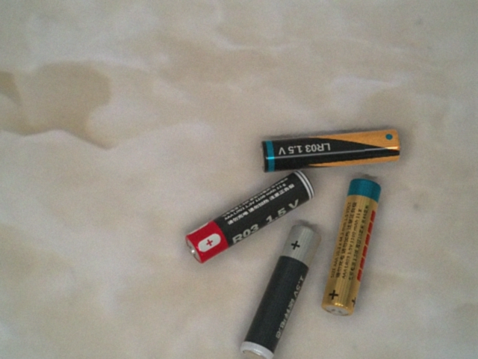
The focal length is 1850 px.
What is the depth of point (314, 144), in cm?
57.2
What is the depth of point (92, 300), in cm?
56.0
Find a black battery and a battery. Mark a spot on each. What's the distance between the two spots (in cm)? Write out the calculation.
Black battery: pixel (294, 194), depth ≈ 56.6 cm
Battery: pixel (362, 145), depth ≈ 57.3 cm
Difference across the image ≈ 2.6 cm
Depth difference = 57.3 − 56.6 = 0.7 cm
Straight-line distance = √(difference across the image² + depth difference²) = √(2.6² + 0.7²) = 2.7 cm
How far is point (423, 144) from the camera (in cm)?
58.5
